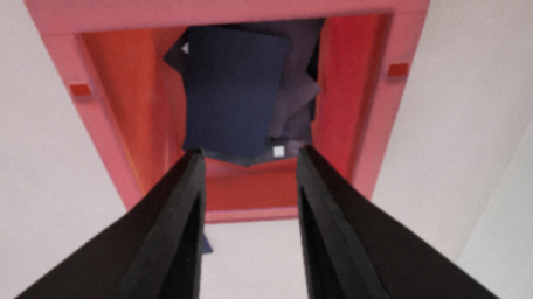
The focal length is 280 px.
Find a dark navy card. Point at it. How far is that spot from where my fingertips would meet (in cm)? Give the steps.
Where the fingertips would meet: at (250, 160), depth ~ 10.1 cm
Dark navy card: at (229, 72), depth ~ 16.4 cm
Forward = object depth - fingertip depth = 16.4 - 10.1 = 6.3 cm
Right of the fingertips ~ -1.2 cm
Down from the fingertips ~ -4.4 cm
Total distance = sqrt(forward**2 + right**2 + down**2) = sqrt(6.3**2 + (-1.2)**2 + (-4.4)**2) = 7.8 cm
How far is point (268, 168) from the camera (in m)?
0.23
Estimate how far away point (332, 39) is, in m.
0.16
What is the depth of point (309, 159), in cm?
8.6
